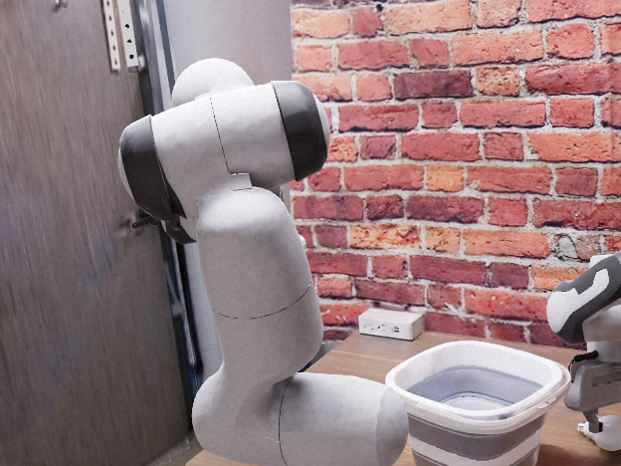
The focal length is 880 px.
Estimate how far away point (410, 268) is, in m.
2.074
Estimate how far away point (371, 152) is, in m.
2.020
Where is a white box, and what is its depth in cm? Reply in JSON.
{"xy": [407, 328], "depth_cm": 203.8}
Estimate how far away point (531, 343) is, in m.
1.955
